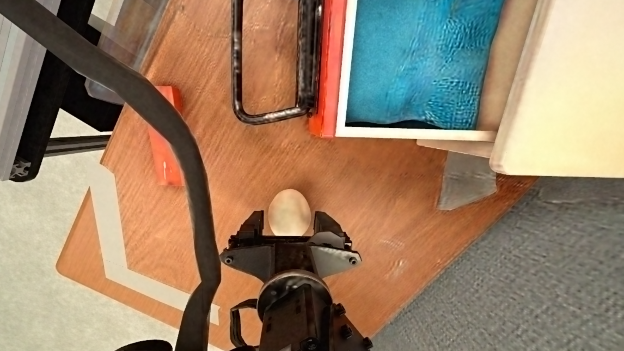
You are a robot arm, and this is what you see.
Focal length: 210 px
Nearer to the end effector: the point at [89, 117] or the point at [300, 139]? Use a full sentence. Between the point at [89, 117] and the point at [300, 139], the end-of-arm tool is nearest to the point at [300, 139].
